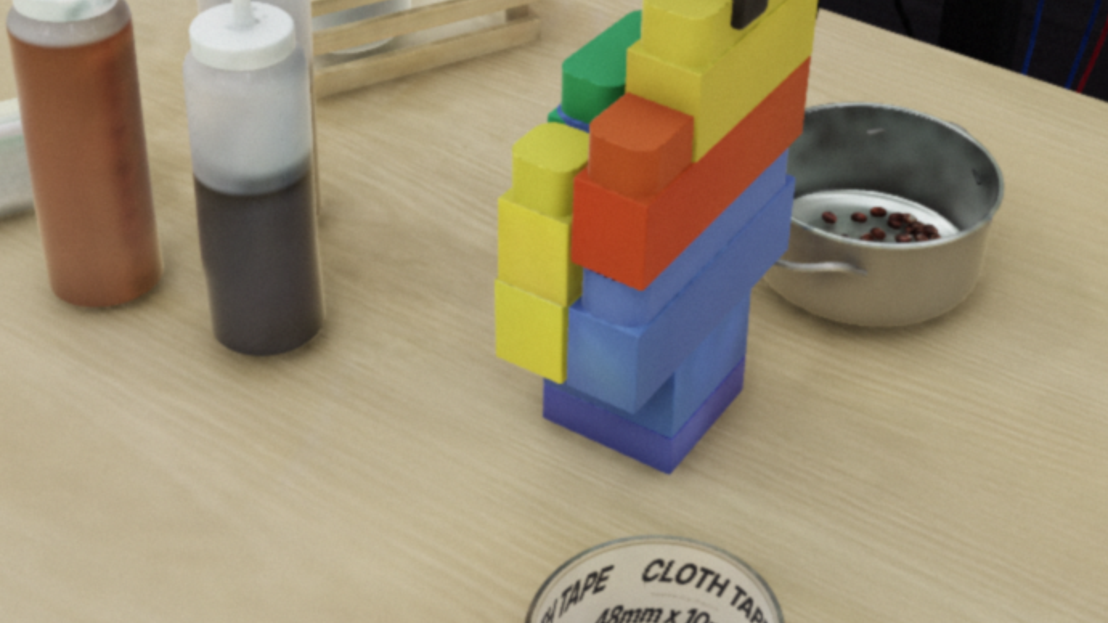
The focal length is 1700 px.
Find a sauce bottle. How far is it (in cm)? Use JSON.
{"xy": [277, 215], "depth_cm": 69.7}
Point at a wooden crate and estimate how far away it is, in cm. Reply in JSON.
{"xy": [476, 23], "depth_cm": 99.0}
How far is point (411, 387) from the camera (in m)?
0.726
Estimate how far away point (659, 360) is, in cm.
64.6
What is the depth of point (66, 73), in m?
0.687
